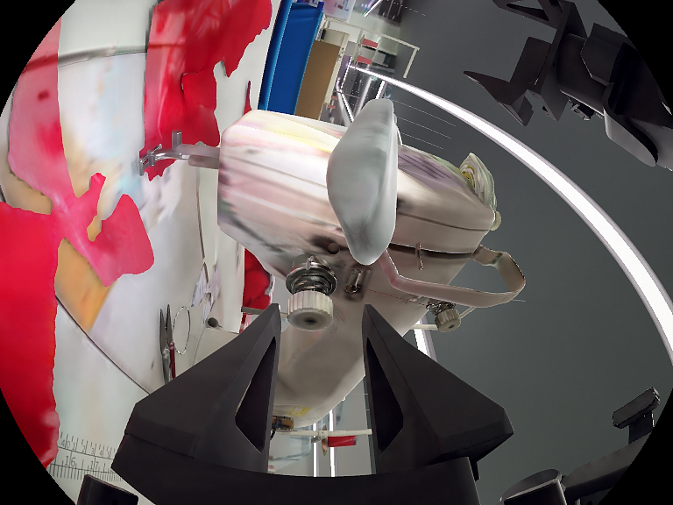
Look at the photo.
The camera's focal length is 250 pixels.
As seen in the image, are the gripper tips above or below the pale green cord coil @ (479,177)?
below
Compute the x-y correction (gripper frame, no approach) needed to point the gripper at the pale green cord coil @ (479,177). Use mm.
92 right, 54 up
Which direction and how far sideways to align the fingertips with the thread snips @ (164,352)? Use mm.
147 left
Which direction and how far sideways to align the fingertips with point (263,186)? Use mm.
27 left
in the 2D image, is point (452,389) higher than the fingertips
no
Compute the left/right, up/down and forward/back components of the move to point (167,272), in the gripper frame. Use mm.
138 left, 28 down, 73 forward
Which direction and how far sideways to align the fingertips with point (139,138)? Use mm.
107 left
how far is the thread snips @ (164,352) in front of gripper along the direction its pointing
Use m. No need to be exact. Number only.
0.03
